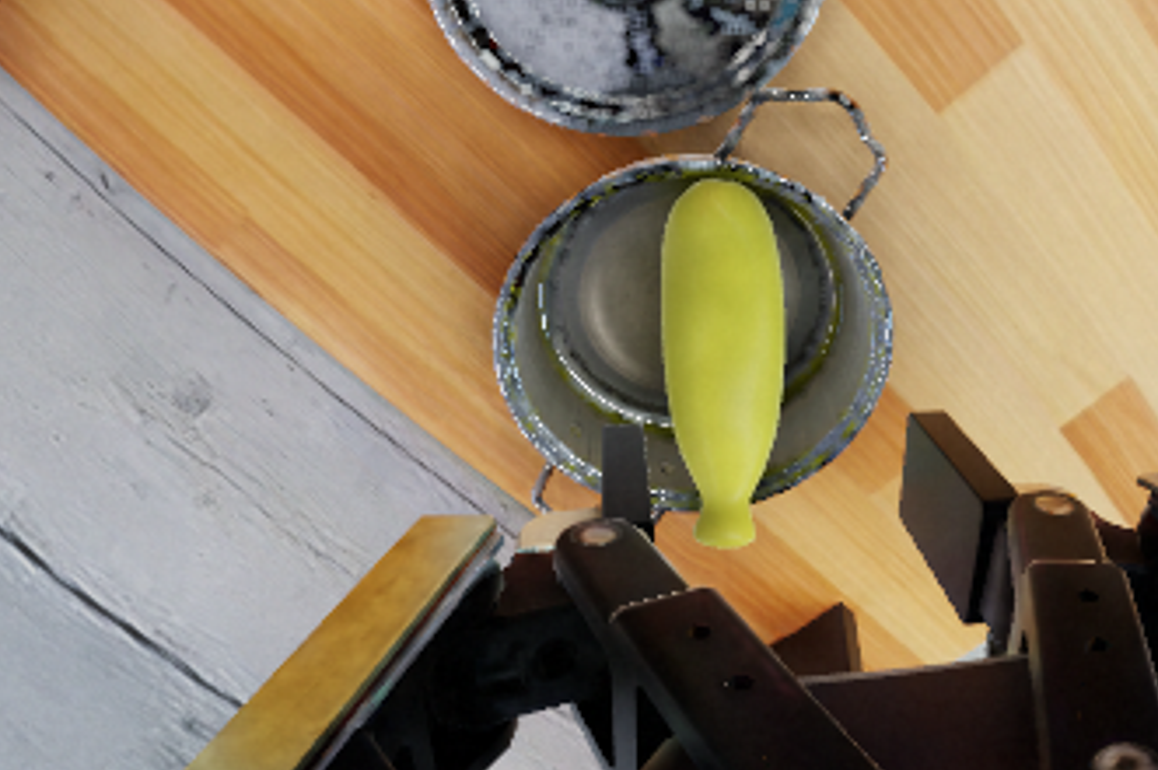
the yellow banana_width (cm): 3.0
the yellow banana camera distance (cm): 22.5
